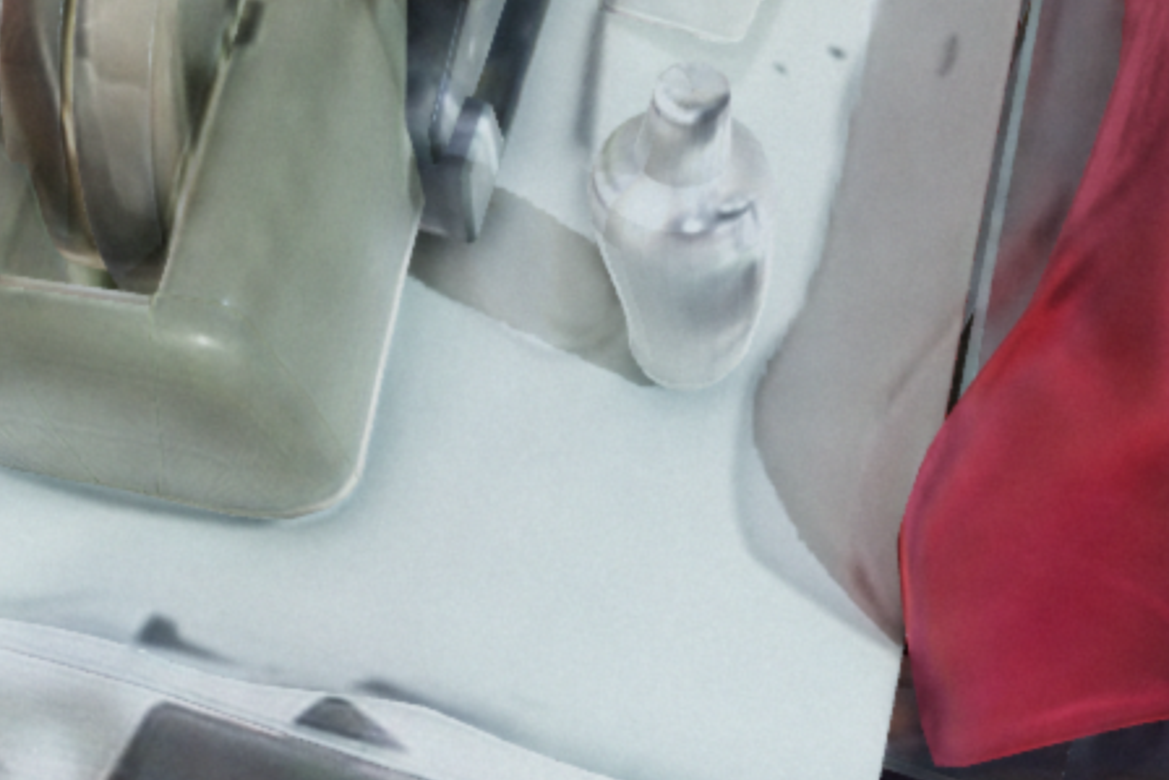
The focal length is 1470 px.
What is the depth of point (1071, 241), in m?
0.312
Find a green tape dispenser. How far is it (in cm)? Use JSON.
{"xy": [236, 277], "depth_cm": 27.3}
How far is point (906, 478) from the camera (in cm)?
35.7
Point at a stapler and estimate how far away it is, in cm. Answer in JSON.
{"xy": [470, 90], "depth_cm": 35.6}
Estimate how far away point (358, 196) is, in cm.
30.8
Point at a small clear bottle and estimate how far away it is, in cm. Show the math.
Position in the image: (656, 189)
Endpoints: (600, 249), (774, 249)
Span in pixels = 774 - 600 = 174 px
True span ~ 3.6 cm
Depth = focal length * true span / span in pixels = 1470 * 3.6 / 174 = 30.4 cm
